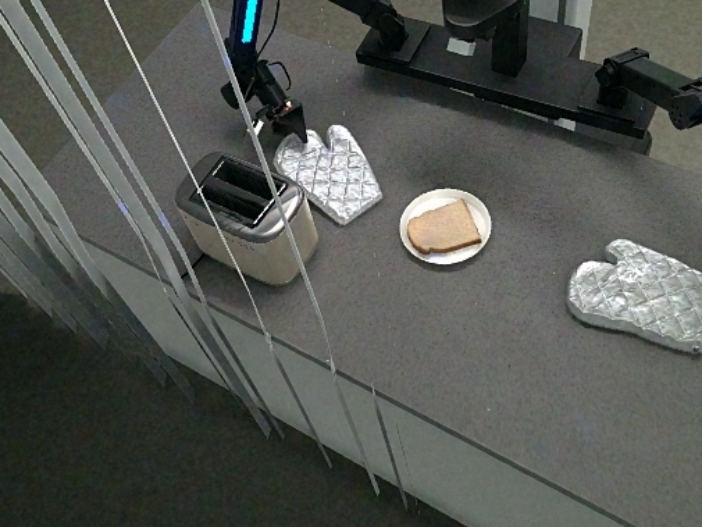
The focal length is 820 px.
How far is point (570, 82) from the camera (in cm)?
174.5
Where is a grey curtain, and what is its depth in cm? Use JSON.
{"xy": [11, 152], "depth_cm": 144.4}
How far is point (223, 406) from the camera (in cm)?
246.9
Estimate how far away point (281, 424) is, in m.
2.41
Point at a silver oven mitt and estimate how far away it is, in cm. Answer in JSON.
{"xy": [298, 159], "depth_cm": 181.4}
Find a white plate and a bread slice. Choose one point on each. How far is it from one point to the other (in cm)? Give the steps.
White plate: at (423, 202), depth ≈ 175.0 cm
Bread slice: at (460, 232), depth ≈ 168.2 cm
Gap across the image ≈ 9.9 cm
Depth gap = 175.0 - 168.2 = 6.8 cm
Distance = sqrt(gap across the image^2 + depth gap^2) = sqrt(9.9^2 + 6.8^2) = 12.0 cm
